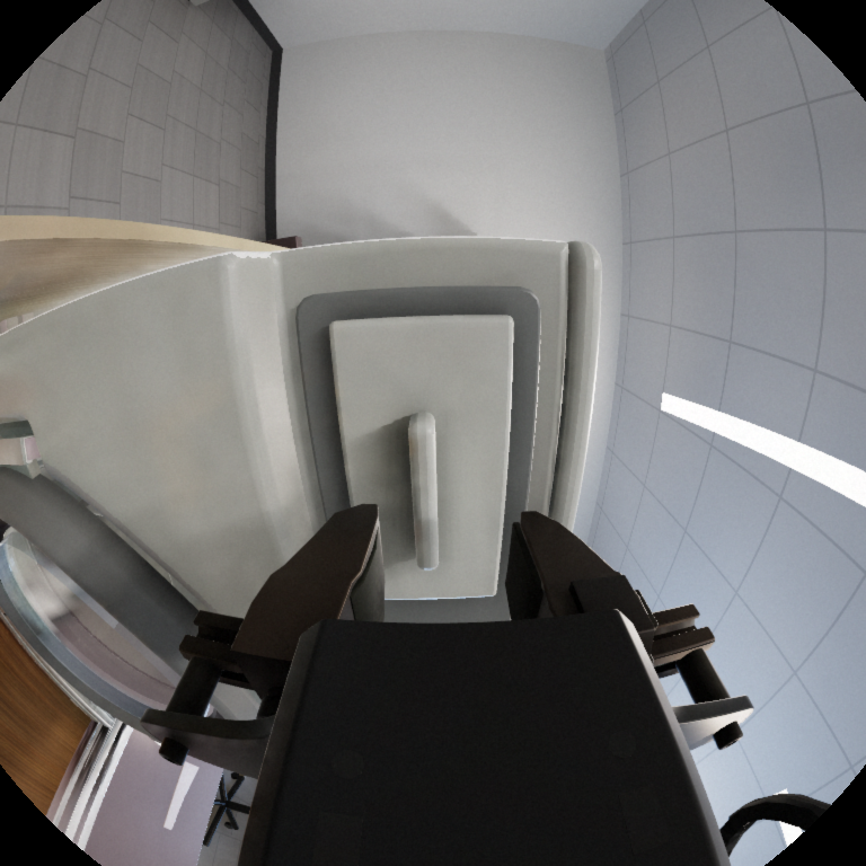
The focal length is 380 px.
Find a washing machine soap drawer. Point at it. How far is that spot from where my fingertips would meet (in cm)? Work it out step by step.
Where the fingertips would meet: at (444, 528), depth ≈ 9.7 cm
Washing machine soap drawer: at (436, 439), depth ≈ 10.6 cm
Ahead = object depth - fingertip depth = 10.6 - 9.7 = 0.9 cm
Right of the fingertips ≈ -0.2 cm
Down from the fingertips ≈ -2.3 cm
Distance = sqrt(ahead^2 + right^2 + down^2) = sqrt(0.9^2 + (-0.2)^2 + (-2.3)^2) = 2.5 cm
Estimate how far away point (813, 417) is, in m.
1.011
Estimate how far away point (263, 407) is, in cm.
9.7
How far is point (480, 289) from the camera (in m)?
0.095
